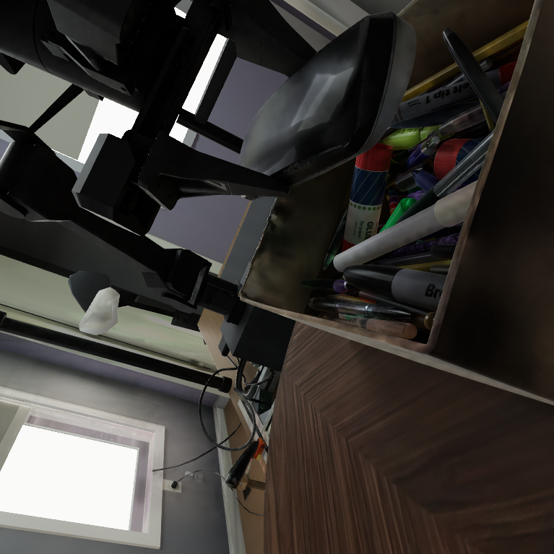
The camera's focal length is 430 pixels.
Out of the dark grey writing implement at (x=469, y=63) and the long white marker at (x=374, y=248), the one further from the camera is the long white marker.
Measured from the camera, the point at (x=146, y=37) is 21.8 cm away.
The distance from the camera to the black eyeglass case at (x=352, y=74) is 17.1 cm.
